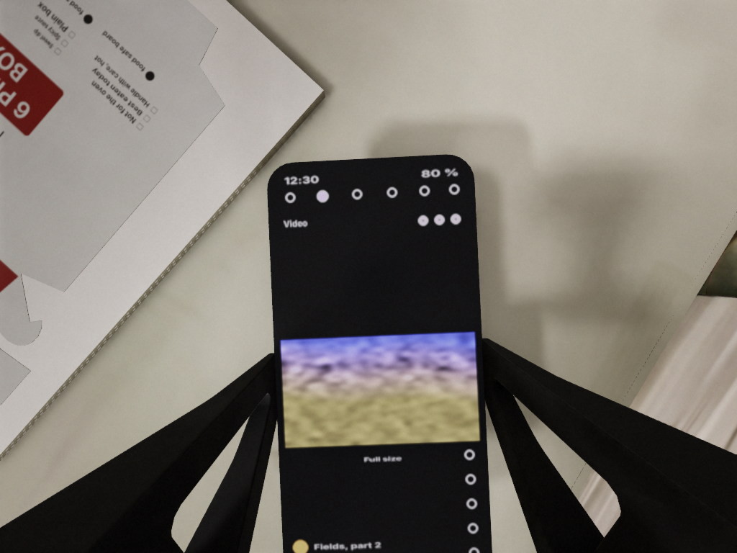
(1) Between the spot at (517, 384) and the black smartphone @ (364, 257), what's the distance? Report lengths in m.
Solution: 0.063
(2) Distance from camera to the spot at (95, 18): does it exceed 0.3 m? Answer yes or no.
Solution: No
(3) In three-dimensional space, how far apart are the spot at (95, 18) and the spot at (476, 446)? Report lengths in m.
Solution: 0.269
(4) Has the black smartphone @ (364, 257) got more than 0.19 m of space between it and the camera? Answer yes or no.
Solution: No
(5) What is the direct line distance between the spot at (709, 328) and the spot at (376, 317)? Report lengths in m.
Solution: 0.969
